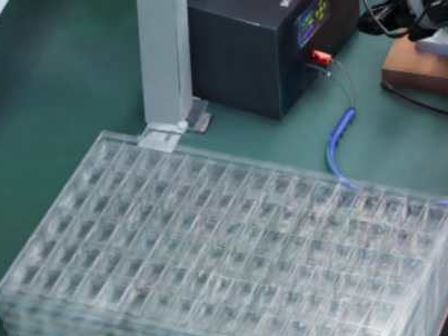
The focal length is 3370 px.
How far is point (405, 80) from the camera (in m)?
3.695
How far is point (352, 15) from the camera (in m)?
3.764
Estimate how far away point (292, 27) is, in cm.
362.4
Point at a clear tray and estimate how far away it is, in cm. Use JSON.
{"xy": [275, 253], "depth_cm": 338.5}
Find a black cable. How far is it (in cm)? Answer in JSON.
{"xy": [390, 90], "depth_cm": 368.7}
